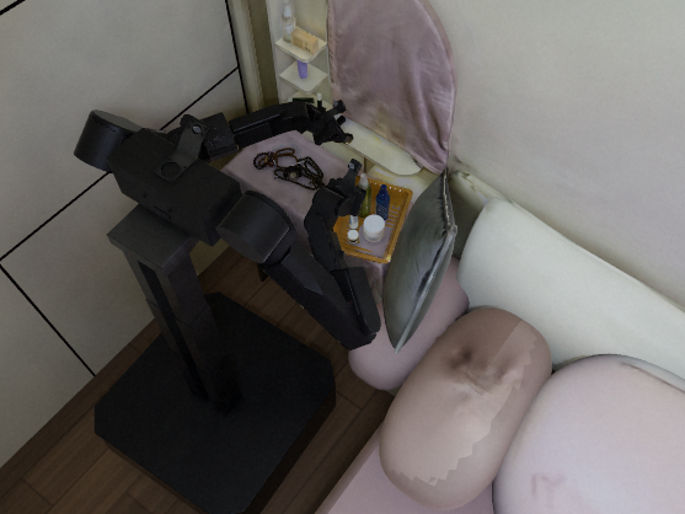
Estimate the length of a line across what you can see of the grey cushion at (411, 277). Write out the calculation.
Real span ≈ 46.0 cm
Endpoints: (388, 338), (448, 187)
Apparent span = sqrt((448 - 388)^2 + (338 - 187)^2) = 162 px
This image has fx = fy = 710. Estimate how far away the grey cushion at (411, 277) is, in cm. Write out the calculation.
Depth = focal length * real span / apparent span = 710 * 46.0 / 162 = 201.6 cm
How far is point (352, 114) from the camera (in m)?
2.194
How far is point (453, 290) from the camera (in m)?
2.170
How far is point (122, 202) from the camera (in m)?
2.183
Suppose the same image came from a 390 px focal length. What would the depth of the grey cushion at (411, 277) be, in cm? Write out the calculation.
Depth = focal length * real span / apparent span = 390 * 46.0 / 162 = 110.7 cm
